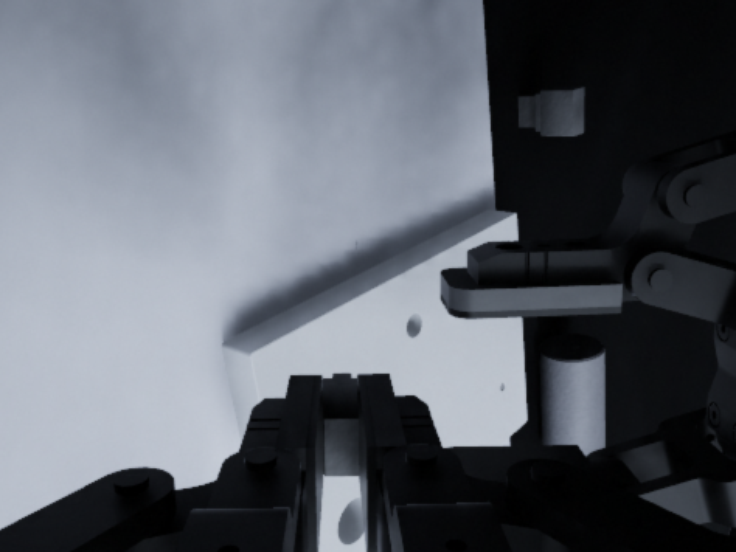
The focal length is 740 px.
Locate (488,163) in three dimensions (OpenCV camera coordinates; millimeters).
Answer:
(52, -49, 318)

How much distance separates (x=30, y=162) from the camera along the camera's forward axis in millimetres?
173

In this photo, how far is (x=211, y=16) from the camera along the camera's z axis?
204mm

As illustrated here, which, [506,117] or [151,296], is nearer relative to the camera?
[151,296]

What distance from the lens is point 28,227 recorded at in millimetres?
175

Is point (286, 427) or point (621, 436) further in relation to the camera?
point (621, 436)

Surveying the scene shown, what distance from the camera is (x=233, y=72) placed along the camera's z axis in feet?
0.697

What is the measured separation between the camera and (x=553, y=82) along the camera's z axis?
361 millimetres

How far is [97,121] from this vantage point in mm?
184

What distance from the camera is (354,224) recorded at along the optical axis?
0.261m

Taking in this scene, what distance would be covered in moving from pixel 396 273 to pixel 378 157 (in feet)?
0.140

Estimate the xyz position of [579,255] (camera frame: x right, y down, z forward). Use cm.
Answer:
(4.7, -0.5, 16.3)

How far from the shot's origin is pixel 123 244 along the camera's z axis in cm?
19.5

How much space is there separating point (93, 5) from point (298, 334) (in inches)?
4.23

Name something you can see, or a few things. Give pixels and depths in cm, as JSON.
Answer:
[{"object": "grey block", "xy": [550, 107], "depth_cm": 32.7}]

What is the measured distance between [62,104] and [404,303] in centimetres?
13.4

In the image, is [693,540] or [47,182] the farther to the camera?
[47,182]

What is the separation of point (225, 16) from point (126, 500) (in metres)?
0.149
